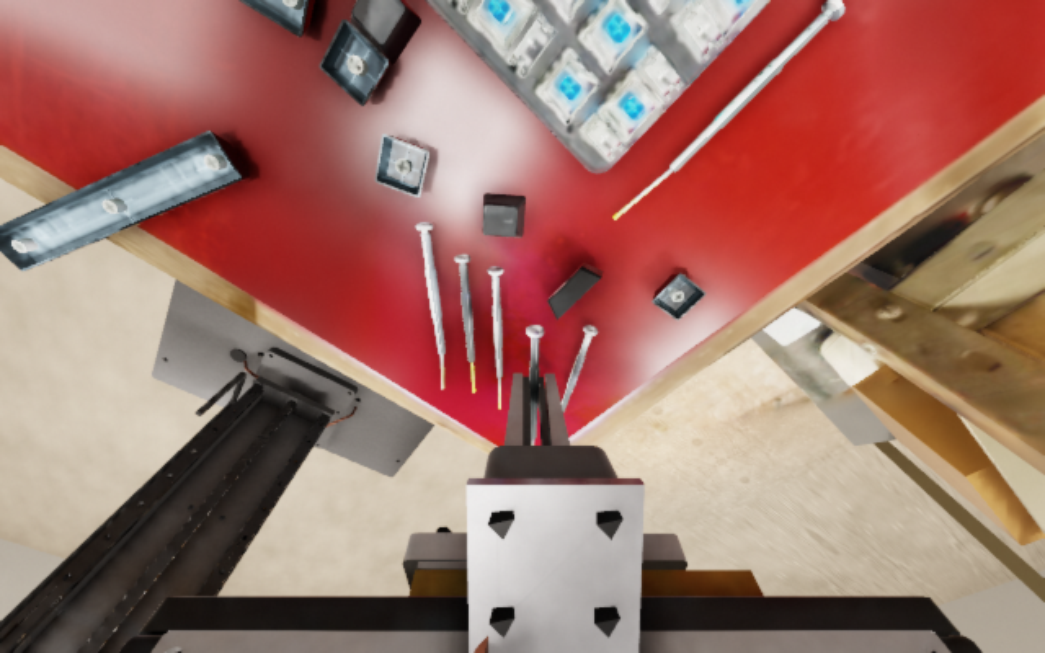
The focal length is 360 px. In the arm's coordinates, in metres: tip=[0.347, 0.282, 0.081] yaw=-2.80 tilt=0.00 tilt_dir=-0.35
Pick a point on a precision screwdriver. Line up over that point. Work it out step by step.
Precision screwdriver: at (466, 310)
Going straight down, the gripper lands at: (532, 344)
Error right in the picture ≈ -0.032 m
Error up in the picture ≈ 0.022 m
Picture right, in the arm's axes = (cos(yaw), sin(yaw)) = (cos(-2.80), sin(-2.80)) = (-0.942, -0.335)
Picture up, in the arm's axes = (-sin(yaw), cos(yaw)) = (0.335, -0.942)
Move = error right × picture right + error up × picture up = -0.032 × (-0.942, -0.335) + 0.022 × (0.335, -0.942) = (0.038, -0.010) m
New position = tip + move = (0.347, 0.282) + (0.038, -0.010) = (0.385, 0.272) m
Distance to move = √(0.038² + (-0.010)²) = 0.039 m
Lined up before moving (within 0.02 m)? 0.039 ≥ 0.02, so no
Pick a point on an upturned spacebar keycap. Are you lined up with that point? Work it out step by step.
Upturned spacebar keycap: at (209, 168)
Going straight down, the gripper lands at: (532, 344)
Error right in the picture ≈ -0.130 m
Error up in the picture ≈ 0.085 m
Picture right, in the arm's axes = (cos(yaw), sin(yaw)) = (cos(-2.80), sin(-2.80)) = (-0.942, -0.335)
Picture up, in the arm's axes = (-sin(yaw), cos(yaw)) = (0.335, -0.942)
Move = error right × picture right + error up × picture up = -0.130 × (-0.942, -0.335) + 0.085 × (0.335, -0.942) = (0.151, -0.037) m
New position = tip + move = (0.347, 0.282) + (0.151, -0.037) = (0.498, 0.245) m
Distance to move = √(0.151² + (-0.037)²) = 0.155 m
Lined up (within 0.02 m)? 0.155 ≥ 0.02, so no
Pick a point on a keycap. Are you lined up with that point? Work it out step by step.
Keycap: at (360, 61)
Going straight down, the gripper lands at: (532, 344)
Error right in the picture ≈ -0.061 m
Error up in the picture ≈ 0.120 m
Picture right, in the arm's axes = (cos(yaw), sin(yaw)) = (cos(-2.80), sin(-2.80)) = (-0.942, -0.335)
Picture up, in the arm's axes = (-sin(yaw), cos(yaw)) = (0.335, -0.942)
Move = error right × picture right + error up × picture up = -0.061 × (-0.942, -0.335) + 0.120 × (0.335, -0.942) = (0.098, -0.093) m
New position = tip + move = (0.347, 0.282) + (0.098, -0.093) = (0.445, 0.189) m
Distance to move = √(0.098² + (-0.093)²) = 0.135 m
Lined up (within 0.02 m)? 0.135 ≥ 0.02, so no
